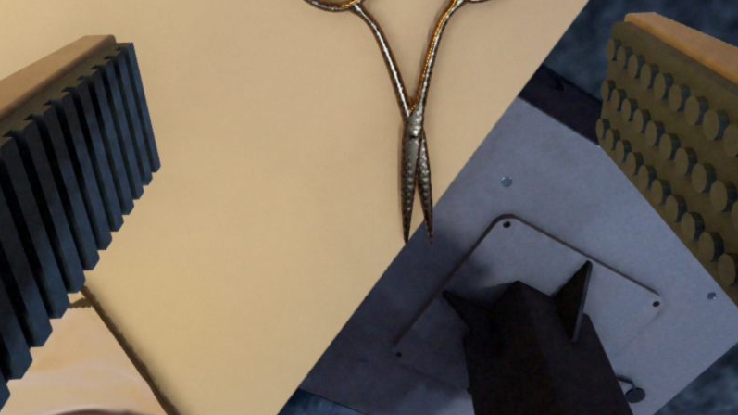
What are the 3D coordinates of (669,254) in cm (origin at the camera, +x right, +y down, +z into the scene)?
(36.3, 5.7, 74.0)

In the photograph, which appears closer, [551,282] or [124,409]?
[124,409]

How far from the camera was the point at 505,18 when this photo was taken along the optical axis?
14.9 cm

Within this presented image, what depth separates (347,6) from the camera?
144 mm

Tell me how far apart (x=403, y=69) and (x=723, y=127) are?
0.338ft

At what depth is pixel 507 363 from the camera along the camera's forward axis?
686mm

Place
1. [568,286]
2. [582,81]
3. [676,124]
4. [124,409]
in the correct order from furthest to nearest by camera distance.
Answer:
1. [582,81]
2. [568,286]
3. [124,409]
4. [676,124]

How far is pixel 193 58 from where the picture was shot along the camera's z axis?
0.507ft

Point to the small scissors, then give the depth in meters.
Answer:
(410, 156), 0.164 meters

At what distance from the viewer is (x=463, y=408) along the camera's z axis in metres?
0.88

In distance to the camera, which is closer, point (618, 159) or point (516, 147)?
point (618, 159)

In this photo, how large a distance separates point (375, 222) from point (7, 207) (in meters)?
0.13

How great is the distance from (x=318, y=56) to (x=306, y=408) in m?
1.25

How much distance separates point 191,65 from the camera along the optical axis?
0.16 metres

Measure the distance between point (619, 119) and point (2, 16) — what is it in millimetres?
142

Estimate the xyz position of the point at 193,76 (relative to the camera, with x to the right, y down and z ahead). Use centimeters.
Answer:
(-4.4, -3.3, 15.7)

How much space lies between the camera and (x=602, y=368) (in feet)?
2.26

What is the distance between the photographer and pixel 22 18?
15.0cm
